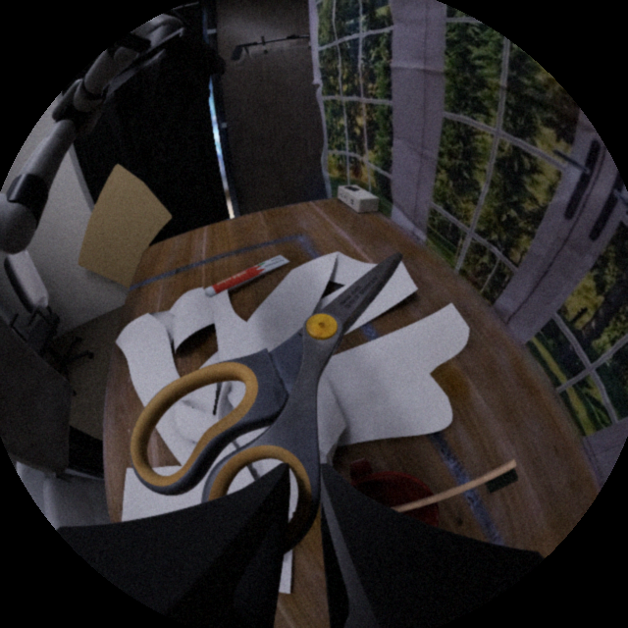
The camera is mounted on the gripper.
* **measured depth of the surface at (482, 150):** 9 inches
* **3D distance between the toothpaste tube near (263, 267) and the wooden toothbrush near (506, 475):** 19 inches
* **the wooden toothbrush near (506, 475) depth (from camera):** 4 inches
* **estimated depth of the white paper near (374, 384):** 11 inches
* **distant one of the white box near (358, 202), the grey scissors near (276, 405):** the white box
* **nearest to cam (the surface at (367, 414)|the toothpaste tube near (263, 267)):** the surface at (367, 414)
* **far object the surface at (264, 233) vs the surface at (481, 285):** the surface at (264, 233)
